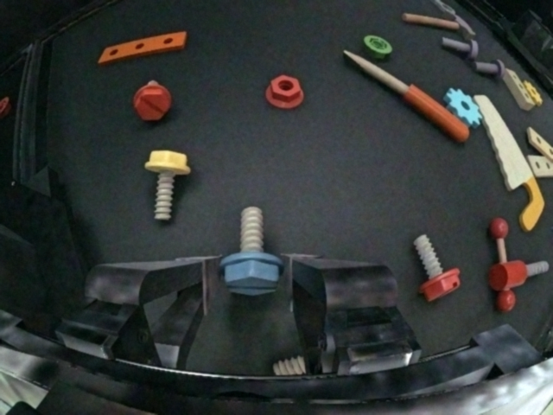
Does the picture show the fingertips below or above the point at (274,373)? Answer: above
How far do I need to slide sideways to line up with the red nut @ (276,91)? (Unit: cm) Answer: 1.3 right
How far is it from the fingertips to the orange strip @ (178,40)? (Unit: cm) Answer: 25.5
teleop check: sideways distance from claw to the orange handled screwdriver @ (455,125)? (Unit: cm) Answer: 18.8 right
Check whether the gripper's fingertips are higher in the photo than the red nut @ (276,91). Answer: no
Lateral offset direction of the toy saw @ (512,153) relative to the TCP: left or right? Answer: right
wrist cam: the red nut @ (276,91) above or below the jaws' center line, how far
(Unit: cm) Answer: 10.4 up
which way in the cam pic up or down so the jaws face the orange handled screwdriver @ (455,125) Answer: up
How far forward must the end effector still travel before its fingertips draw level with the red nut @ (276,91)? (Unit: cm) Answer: 9.7
